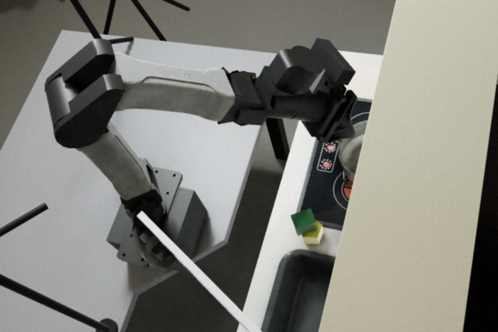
Q: Find the true width of the green block @ (308, 224).
A: 3.6 cm
Q: Depth to the green block @ (308, 224), please.
A: 90.7 cm
